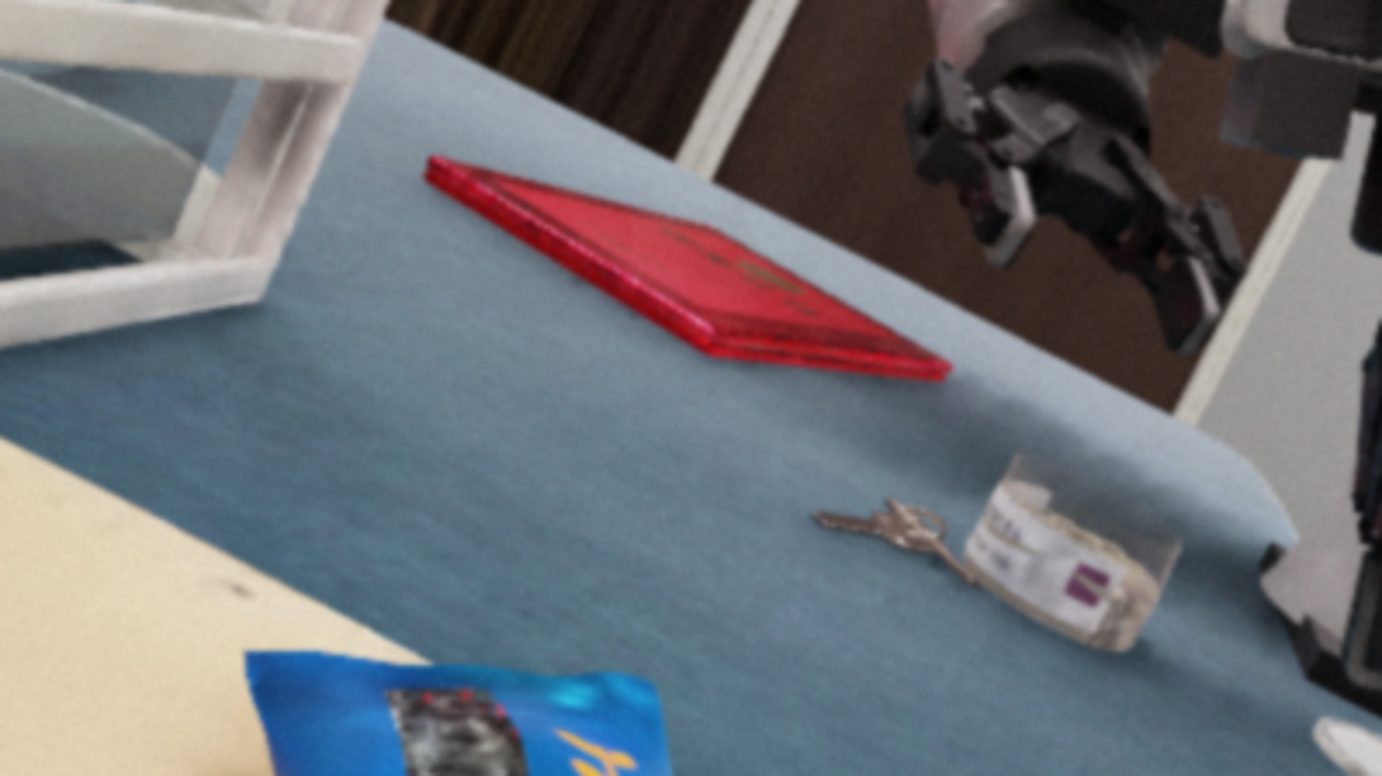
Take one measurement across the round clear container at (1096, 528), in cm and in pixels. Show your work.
True span ≈ 5.7 cm
Edge pixels: (985, 509), (1158, 595)
Apparent span = sqrt((1158 - 985)^2 + (595 - 509)^2) = 193 px
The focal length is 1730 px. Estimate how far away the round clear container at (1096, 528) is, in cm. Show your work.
Distance = focal length * true span / apparent span = 1730 * 5.7 / 193 = 51.1 cm
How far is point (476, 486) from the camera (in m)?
0.391
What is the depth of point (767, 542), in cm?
45.6
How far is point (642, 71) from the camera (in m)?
1.496
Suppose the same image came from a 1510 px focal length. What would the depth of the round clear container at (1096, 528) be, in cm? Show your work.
Distance = focal length * true span / apparent span = 1510 * 5.7 / 193 = 44.6 cm
